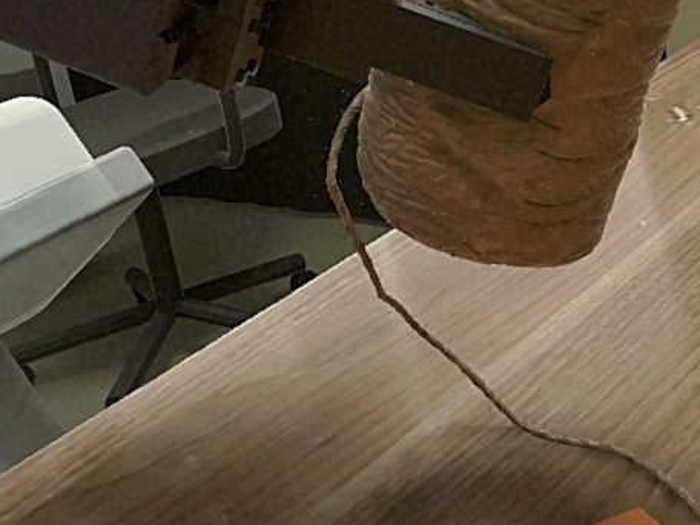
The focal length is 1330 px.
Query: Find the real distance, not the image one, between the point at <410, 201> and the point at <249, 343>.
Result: ~0.166 metres
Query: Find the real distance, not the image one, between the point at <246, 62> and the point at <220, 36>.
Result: ~0.016 metres
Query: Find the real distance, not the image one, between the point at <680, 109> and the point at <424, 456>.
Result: ~0.311 metres
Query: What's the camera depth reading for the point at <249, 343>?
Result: 0.473 metres, roughly.
